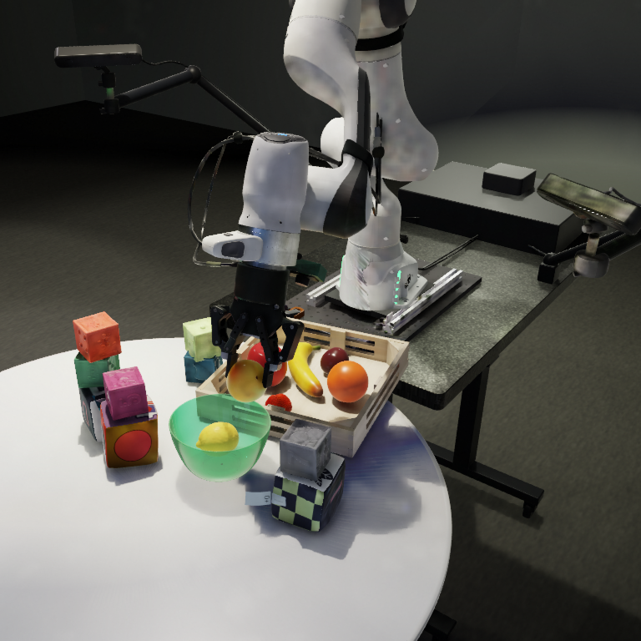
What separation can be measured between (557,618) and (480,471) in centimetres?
57.5

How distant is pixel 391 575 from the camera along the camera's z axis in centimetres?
94.8

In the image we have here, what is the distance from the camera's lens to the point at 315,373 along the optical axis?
1369mm

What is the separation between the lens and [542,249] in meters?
1.962

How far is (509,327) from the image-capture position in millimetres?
1626

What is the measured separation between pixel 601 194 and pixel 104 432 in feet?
2.574

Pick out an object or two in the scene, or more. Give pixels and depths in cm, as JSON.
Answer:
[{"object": "patterned toy block", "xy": [300, 494], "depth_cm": 99.4}, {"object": "peach", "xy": [239, 380], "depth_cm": 104.3}, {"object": "orange fruit", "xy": [353, 388], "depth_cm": 124.6}, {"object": "grey block", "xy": [303, 454], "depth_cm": 98.2}, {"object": "multicoloured toy block", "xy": [122, 449], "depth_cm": 111.1}]

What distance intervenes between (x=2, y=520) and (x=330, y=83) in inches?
30.80

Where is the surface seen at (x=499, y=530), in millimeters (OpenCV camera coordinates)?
(607, 711, 2506)

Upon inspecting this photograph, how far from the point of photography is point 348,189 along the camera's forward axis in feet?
3.463

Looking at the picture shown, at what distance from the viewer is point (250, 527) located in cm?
102.1

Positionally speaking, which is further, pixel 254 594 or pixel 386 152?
pixel 386 152

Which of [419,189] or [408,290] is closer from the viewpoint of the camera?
[408,290]

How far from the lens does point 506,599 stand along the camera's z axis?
7.377ft

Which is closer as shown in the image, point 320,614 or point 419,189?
point 320,614

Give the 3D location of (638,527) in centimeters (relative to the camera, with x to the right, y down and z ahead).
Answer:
(108.9, 70.7, 253.0)

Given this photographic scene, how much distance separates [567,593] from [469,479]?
1.852 feet

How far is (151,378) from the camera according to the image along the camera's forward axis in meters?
1.352
